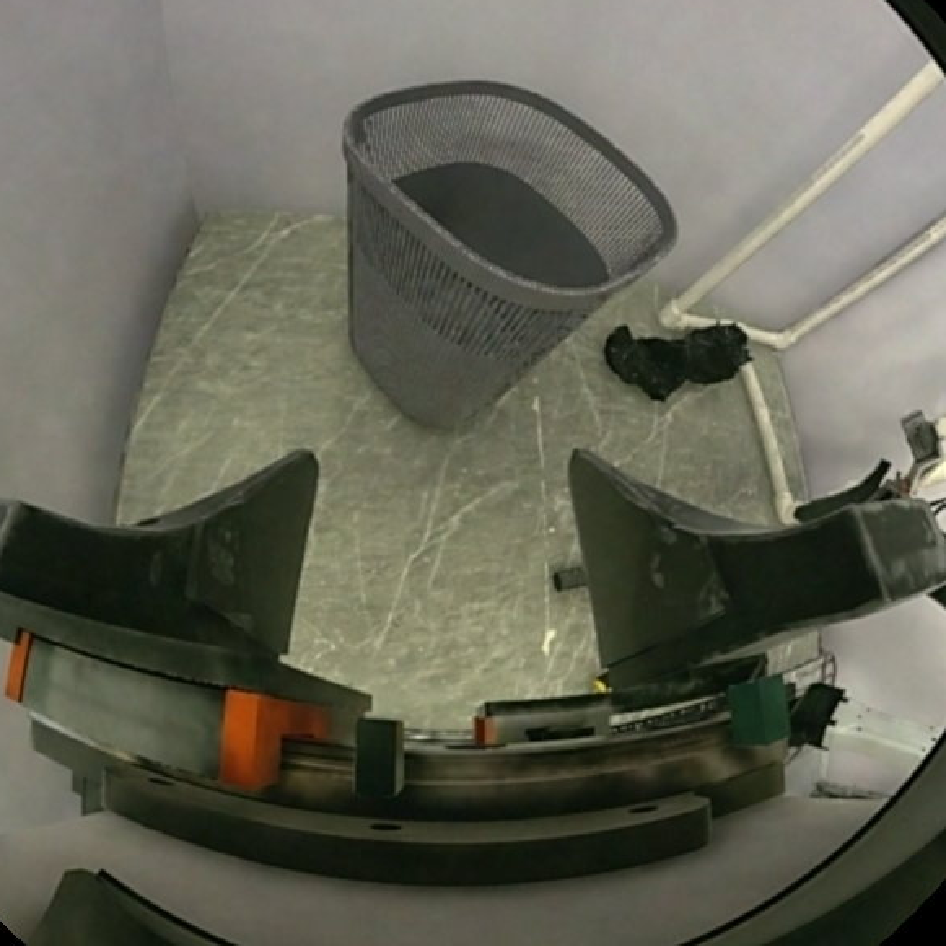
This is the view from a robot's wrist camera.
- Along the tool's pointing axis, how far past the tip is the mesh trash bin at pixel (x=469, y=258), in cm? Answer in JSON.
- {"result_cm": 14.6}
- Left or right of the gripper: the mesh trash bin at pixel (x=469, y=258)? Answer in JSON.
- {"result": "right"}
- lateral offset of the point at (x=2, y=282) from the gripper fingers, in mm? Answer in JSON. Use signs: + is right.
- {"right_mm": -352}
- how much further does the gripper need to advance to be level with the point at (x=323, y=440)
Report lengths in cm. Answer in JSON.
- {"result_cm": 20.6}
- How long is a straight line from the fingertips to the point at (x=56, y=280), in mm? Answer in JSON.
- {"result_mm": 423}
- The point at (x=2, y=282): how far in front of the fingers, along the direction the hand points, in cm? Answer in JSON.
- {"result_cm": 14.7}
